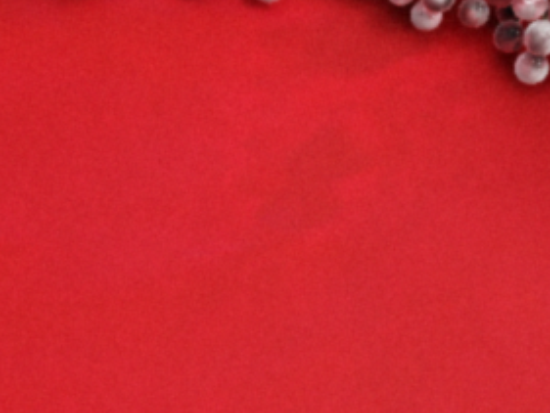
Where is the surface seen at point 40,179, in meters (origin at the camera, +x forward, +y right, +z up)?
(0.422, -0.111, 0.013)

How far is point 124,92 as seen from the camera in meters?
0.45

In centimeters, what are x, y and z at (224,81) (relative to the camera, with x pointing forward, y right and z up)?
(46.3, -2.6, 6.5)

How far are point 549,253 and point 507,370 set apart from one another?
0.224 ft

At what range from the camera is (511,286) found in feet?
1.43

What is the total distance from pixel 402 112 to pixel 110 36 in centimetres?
15.8

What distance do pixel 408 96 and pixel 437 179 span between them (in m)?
0.05

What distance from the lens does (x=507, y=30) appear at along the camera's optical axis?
0.48m

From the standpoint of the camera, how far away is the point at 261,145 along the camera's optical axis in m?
0.45

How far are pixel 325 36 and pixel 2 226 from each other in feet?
0.65

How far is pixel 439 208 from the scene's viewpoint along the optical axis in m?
0.45

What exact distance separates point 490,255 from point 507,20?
14.0 centimetres

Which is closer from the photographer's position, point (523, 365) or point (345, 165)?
point (523, 365)

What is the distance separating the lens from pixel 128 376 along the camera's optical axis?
0.39 m

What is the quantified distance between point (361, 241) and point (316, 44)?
4.63 inches

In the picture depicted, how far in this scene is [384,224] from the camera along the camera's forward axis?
43.9 cm

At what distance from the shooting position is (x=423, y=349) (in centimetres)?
41.3

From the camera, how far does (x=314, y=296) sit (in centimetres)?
41.6

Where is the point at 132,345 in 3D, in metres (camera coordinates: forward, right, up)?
(0.393, -0.063, -0.061)
